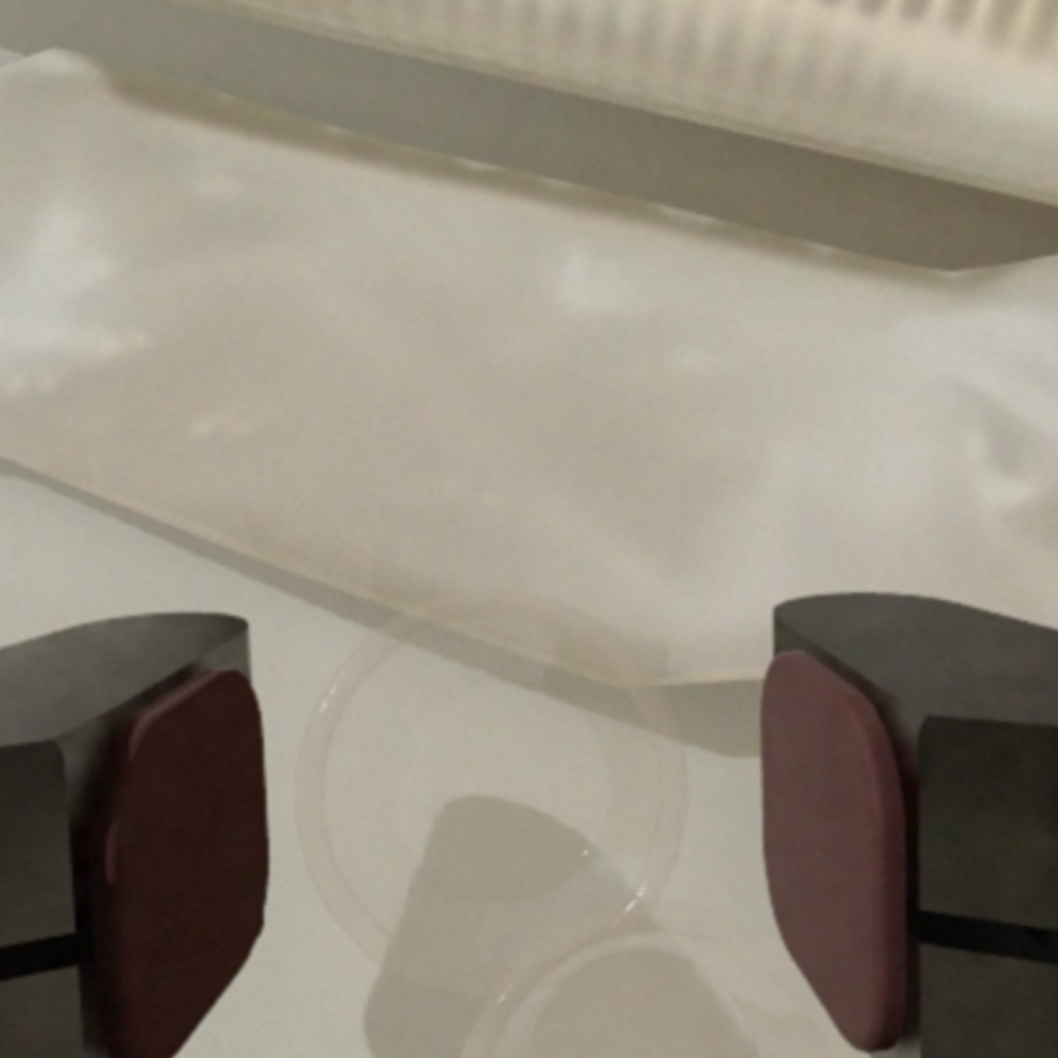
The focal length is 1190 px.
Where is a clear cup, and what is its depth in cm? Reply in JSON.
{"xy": [425, 810], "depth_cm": 16.4}
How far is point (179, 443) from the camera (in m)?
0.16
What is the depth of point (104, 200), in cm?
17.8
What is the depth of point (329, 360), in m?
0.16
